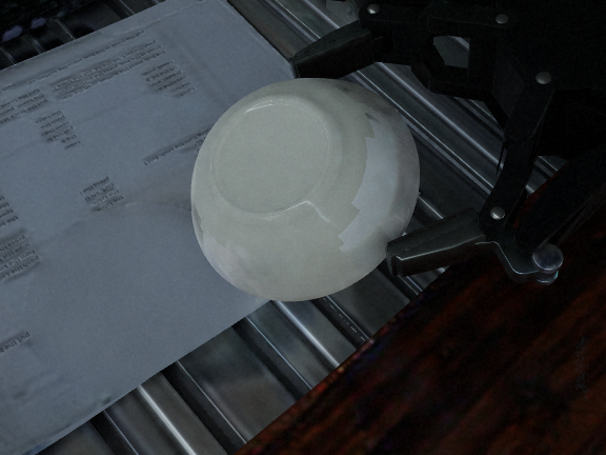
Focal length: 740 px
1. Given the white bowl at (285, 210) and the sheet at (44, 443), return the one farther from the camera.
the sheet
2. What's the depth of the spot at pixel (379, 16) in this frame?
31.5 centimeters
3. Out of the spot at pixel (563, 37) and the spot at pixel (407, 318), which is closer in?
the spot at pixel (563, 37)
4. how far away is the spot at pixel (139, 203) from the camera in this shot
40.3 centimeters
